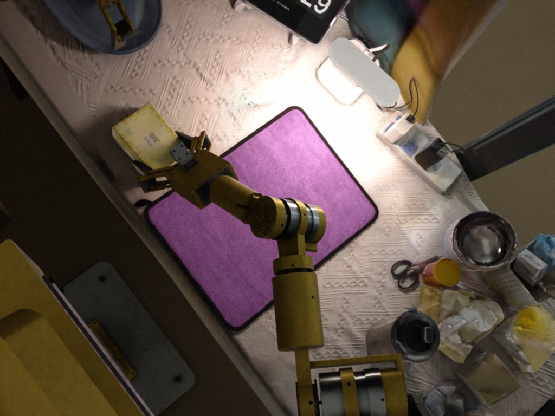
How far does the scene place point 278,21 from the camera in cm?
133.7

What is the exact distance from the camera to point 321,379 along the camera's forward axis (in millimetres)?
865

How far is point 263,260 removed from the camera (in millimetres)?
1245

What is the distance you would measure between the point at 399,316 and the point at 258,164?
40.4cm

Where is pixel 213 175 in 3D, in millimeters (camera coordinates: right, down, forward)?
(-104, -53, 1037)

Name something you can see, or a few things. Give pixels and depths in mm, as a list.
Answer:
- desk lamp [351, 63]: 1092 mm
- blue grey packet [443, 390]: 1247 mm
- steel travel mug [374, 336]: 1203 mm

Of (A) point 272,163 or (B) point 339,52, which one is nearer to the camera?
(B) point 339,52

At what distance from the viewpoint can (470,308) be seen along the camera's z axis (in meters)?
1.26

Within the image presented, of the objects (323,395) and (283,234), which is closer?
(323,395)

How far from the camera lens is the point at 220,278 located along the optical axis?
121.5cm

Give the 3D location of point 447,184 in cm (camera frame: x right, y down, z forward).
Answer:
(35.9, -4.9, 135.5)

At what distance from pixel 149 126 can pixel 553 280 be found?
2.800ft

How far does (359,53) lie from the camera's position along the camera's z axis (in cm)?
110.3

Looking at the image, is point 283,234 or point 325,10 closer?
point 283,234

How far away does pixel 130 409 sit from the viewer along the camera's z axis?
1.932ft

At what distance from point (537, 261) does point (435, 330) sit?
265mm

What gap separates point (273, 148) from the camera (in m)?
1.29

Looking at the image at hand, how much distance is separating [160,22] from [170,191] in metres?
0.33
